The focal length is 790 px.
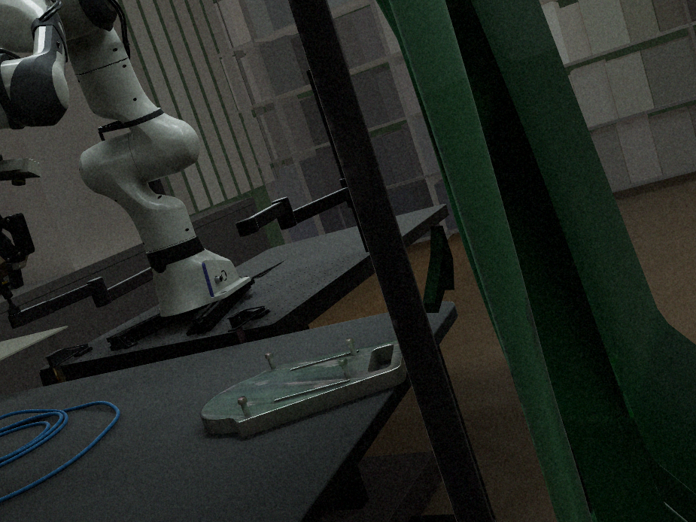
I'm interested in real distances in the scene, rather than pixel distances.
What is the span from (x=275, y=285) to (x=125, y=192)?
0.403 meters

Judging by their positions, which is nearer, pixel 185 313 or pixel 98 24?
pixel 98 24

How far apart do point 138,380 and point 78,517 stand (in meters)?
0.550

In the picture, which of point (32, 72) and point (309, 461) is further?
point (32, 72)

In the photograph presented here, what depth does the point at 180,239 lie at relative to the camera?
1641 mm

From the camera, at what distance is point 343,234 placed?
2.361 meters

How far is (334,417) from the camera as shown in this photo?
92.8 cm

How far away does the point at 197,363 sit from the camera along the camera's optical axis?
4.612 feet

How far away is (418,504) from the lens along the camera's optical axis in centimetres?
213.4

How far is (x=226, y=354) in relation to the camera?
140.1 cm

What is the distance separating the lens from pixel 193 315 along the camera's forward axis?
1782 millimetres

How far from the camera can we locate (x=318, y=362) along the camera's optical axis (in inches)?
42.85

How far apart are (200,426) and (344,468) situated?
32.2 centimetres

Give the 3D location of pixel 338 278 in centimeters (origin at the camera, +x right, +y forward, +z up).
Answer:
(-1.9, 166.5, -3.7)

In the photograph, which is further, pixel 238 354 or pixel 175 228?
pixel 175 228

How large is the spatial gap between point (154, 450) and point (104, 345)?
0.816 m

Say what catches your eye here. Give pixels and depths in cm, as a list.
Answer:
- blue cable (12, 429): 135.7 cm
- flat plate (298, 390): 99.5 cm

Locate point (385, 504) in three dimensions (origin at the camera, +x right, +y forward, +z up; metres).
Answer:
(0.098, 2.067, -0.636)
